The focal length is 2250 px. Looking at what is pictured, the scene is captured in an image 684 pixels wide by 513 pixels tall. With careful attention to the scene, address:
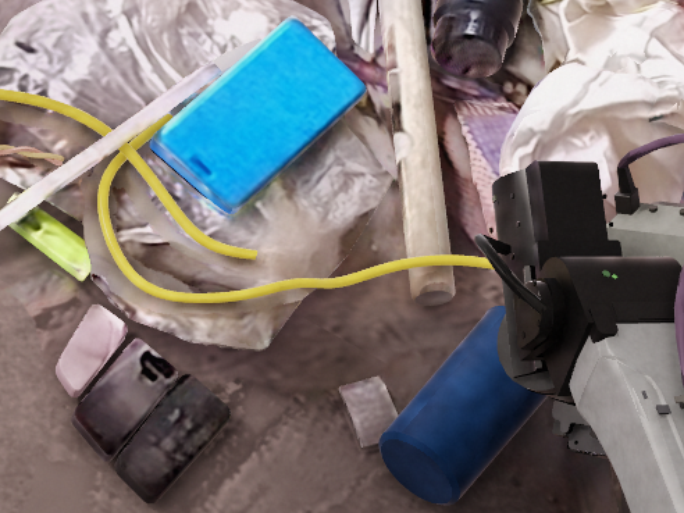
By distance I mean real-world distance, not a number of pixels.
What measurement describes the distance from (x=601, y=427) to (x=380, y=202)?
429 millimetres

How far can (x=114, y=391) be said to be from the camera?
142.5 cm

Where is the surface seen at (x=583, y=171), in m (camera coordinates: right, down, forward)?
(0.134, -0.047, 1.256)

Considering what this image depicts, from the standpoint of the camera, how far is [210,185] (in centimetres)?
149.9

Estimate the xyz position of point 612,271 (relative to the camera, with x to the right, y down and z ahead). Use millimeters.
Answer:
(141, 8, 1179)

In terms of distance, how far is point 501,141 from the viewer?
1.585 metres

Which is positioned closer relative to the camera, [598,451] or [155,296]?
[598,451]

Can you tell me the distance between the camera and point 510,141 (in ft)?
5.028

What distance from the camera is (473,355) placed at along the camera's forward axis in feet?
4.770

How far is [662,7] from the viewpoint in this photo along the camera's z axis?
1.597 metres

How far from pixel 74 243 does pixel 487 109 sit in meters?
0.324

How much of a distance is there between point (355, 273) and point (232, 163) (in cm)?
11.3

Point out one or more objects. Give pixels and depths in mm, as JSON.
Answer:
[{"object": "blue plastic cup", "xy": [449, 459], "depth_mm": 1412}, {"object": "beige pole", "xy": [410, 38], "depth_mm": 1578}, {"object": "dark rectangular block", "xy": [136, 395], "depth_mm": 1428}, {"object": "small pale pink block", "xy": [77, 355], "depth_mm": 1428}, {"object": "bright blue block", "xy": [243, 107], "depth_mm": 1527}]

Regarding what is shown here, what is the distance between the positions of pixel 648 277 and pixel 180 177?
17.05 inches

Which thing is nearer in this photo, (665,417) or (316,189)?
(665,417)

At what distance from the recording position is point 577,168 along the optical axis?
1256mm

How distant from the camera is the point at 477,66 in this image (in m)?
1.589

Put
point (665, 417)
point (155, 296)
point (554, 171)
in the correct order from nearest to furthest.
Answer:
point (665, 417) → point (554, 171) → point (155, 296)
